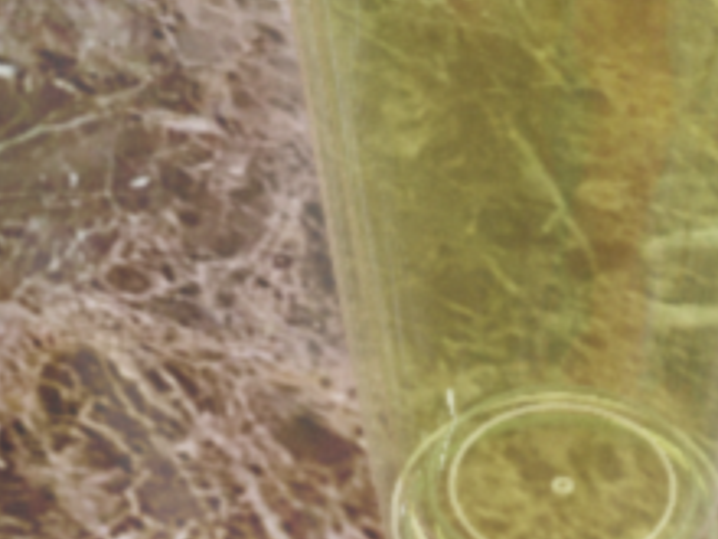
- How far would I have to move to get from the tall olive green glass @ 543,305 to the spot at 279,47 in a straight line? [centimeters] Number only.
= 17.5
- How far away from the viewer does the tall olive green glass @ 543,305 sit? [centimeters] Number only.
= 40.5
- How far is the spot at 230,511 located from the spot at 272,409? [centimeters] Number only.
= 2.2
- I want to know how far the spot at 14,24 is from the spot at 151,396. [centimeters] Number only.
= 9.7
